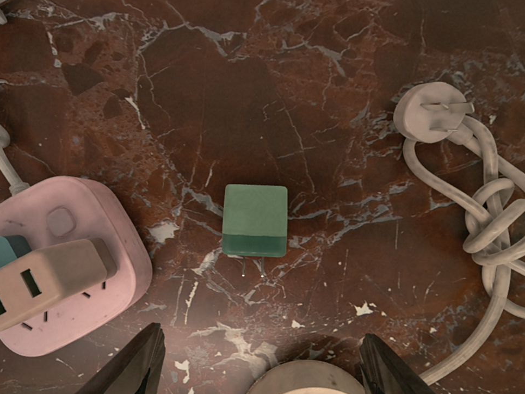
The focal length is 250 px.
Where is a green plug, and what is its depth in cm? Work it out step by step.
Pixel: (253, 219)
Edge pixels: (222, 230), (286, 232)
Size in the image = √((286 - 222)² + (232 - 230)²) = 64 px
Physical size ≈ 4.0 cm
Distance from the camera = focal length · physical size / size in the image = 250 · 4.0 / 64 = 15.6 cm
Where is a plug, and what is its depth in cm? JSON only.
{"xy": [16, 303], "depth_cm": 10.9}
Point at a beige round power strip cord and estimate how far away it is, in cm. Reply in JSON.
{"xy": [496, 310], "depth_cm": 16.2}
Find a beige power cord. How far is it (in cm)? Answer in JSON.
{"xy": [418, 107], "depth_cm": 15.2}
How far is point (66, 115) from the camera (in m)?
0.186
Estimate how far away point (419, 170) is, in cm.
16.5
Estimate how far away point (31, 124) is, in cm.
18.6
